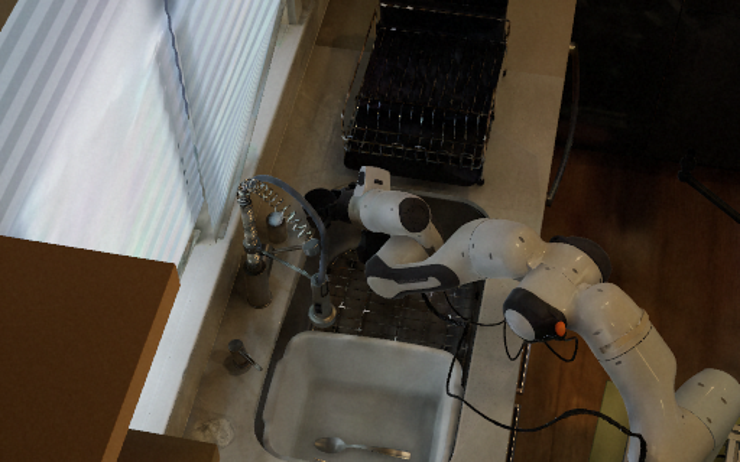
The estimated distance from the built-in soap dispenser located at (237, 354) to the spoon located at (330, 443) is 0.32 m.
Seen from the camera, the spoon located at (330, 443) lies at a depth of 2.53 m.
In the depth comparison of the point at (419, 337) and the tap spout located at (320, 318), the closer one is the tap spout located at (320, 318).
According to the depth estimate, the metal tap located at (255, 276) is 2.41 m from the camera.
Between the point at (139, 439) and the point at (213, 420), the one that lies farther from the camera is the point at (213, 420).
